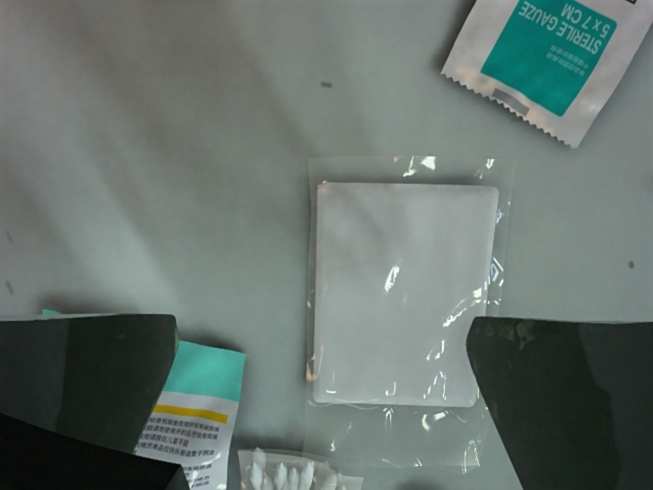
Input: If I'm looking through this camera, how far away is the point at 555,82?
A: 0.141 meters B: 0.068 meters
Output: A
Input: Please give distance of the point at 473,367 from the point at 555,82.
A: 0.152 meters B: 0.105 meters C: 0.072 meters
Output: B
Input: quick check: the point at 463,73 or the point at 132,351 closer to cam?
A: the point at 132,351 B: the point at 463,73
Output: A
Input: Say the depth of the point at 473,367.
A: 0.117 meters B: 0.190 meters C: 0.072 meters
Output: A
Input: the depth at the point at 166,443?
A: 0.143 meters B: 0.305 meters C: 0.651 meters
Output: A
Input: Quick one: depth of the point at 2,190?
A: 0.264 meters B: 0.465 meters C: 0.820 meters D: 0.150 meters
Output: D
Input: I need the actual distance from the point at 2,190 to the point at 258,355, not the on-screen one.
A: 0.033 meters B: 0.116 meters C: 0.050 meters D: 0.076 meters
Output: B
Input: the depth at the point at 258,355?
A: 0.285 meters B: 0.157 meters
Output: B
